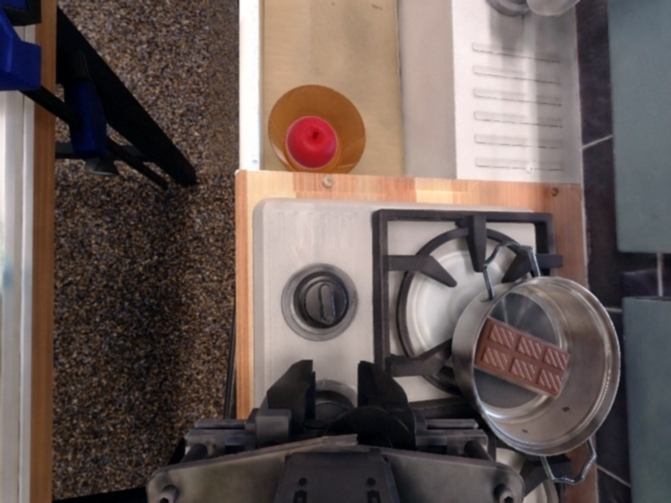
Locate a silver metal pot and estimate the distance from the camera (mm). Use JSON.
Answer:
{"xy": [580, 392], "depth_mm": 189}

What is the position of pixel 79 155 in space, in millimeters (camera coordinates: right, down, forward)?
(-176, -67, 209)

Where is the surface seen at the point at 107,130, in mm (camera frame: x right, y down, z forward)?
(-495, -263, 661)

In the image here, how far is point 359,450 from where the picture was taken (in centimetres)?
8.2

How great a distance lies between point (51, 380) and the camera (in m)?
0.194

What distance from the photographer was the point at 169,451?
0.661m

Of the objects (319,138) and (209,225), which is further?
(209,225)

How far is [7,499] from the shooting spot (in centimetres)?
15.6

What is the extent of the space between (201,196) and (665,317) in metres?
0.736

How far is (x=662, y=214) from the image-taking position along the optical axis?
173 mm

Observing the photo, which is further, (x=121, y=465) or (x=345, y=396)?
(x=121, y=465)

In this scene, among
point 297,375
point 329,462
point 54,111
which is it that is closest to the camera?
point 329,462

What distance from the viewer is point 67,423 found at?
2.052 feet

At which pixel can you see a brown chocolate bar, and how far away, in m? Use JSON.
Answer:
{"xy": [524, 357], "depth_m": 0.185}

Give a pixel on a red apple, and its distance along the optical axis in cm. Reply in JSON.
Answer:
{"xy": [303, 140], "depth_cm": 25.6}

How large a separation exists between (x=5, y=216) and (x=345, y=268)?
0.185m

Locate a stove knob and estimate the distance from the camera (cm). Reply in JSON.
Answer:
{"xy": [319, 293], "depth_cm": 17.3}

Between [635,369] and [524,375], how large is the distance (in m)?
0.074

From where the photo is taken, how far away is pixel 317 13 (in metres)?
0.310

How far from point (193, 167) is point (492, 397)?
71.4 centimetres

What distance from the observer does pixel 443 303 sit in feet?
0.671
